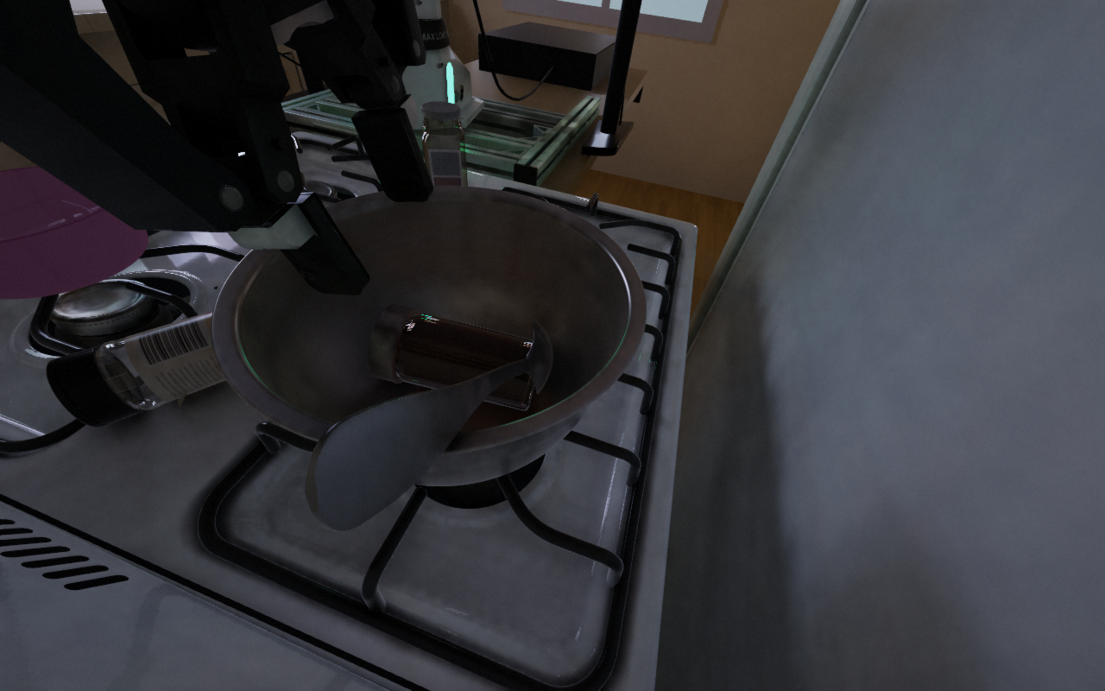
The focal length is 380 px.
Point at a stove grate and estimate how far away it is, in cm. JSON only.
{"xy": [262, 567], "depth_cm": 18.8}
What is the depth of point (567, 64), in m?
1.104
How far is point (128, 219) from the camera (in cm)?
8.9
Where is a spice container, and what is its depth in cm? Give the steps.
Pixel: (184, 358)
Edges: (152, 329), (173, 400)
Span in the image = √((173 − 152)² + (400 − 329)²) = 74 px
Actual span ≈ 4.4 cm
Distance = focal length × actual span / span in the image = 380 × 4.4 / 74 = 22.6 cm
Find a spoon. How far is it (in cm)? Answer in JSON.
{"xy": [344, 455], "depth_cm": 7.2}
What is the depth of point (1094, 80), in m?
0.142
